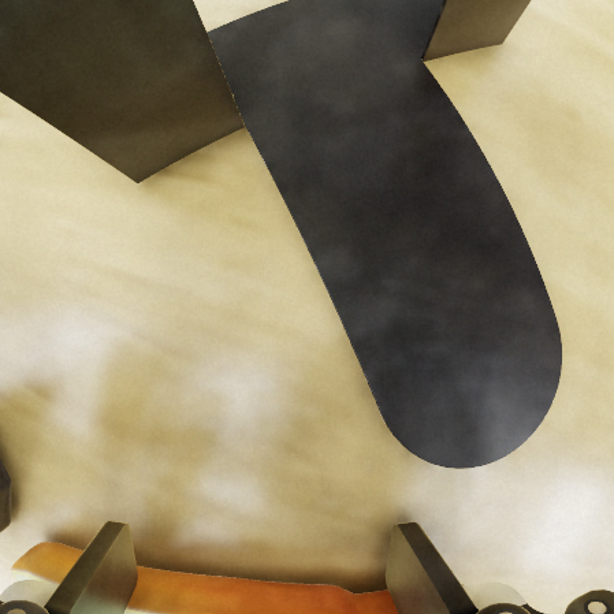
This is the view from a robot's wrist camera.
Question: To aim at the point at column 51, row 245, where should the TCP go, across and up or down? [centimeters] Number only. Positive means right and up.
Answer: -6.3, 8.5

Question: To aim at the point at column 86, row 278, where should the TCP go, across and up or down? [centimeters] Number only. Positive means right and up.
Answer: -4.9, 7.4

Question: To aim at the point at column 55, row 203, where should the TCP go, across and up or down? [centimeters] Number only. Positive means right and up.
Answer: -6.3, 9.8

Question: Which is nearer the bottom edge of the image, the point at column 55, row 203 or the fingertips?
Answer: the fingertips

